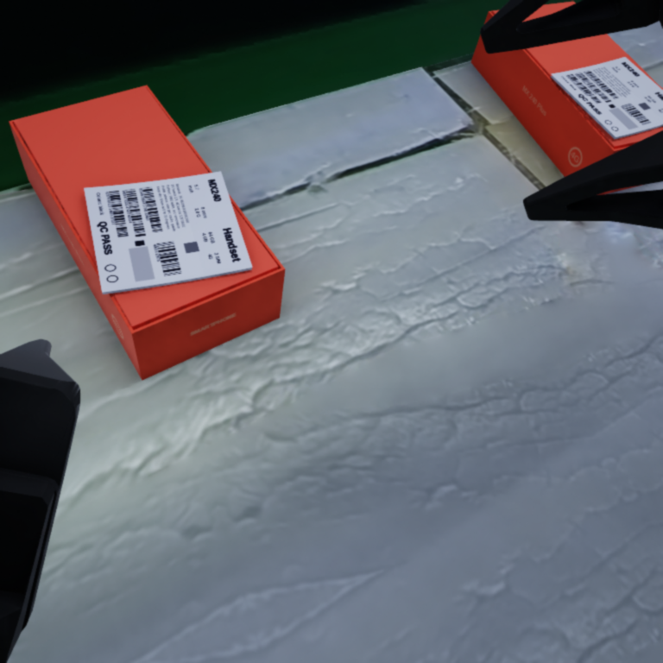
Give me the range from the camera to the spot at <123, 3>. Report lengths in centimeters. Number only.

58.3

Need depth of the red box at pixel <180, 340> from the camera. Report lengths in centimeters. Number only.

35.7

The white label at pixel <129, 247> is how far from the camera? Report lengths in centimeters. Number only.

35.0

